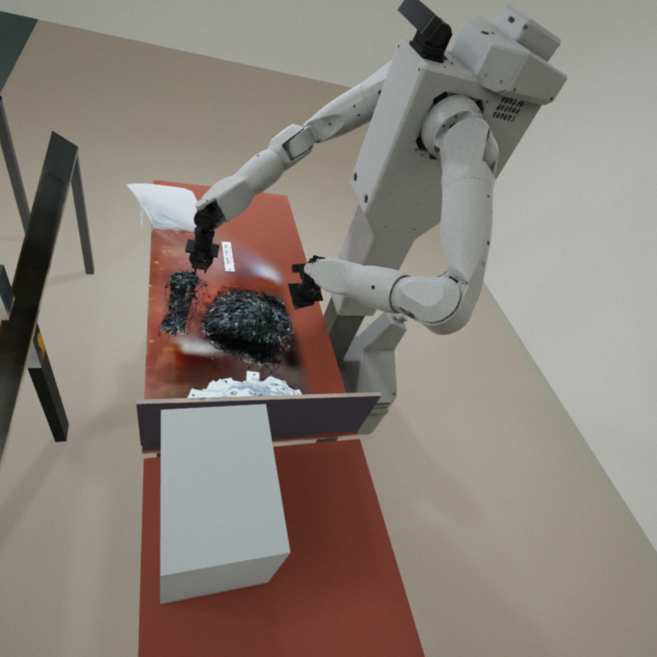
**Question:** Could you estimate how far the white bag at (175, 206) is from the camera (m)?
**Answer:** 1.71

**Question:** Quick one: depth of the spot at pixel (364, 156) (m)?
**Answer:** 1.33

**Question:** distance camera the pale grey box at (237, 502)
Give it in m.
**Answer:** 0.86

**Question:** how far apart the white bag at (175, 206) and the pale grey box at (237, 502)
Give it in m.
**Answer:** 1.26

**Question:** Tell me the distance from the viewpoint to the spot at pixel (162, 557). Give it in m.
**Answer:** 0.76

